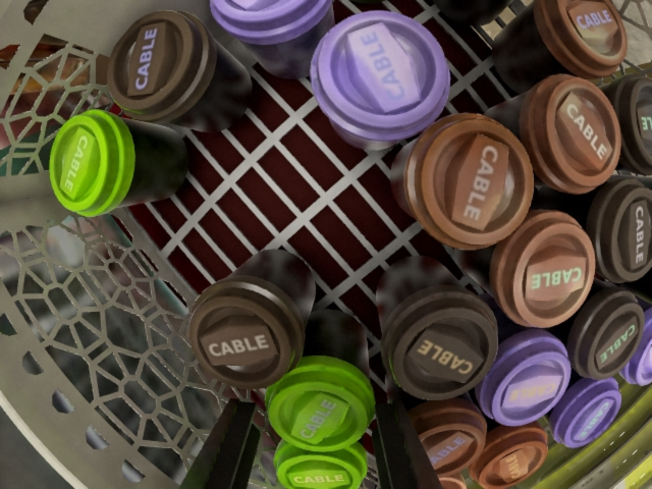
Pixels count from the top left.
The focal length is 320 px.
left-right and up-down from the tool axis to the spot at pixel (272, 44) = Left by 1.7 cm; up by 16.1 cm.
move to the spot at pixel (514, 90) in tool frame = Right by 11.7 cm; up by 16.5 cm; forward by 4.6 cm.
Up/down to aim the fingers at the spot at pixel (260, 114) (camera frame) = Up.
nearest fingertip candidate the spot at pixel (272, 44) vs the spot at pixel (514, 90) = The spot at pixel (272, 44).
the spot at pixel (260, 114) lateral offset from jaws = Left by 3.4 cm.
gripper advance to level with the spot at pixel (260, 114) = 6.6 cm.
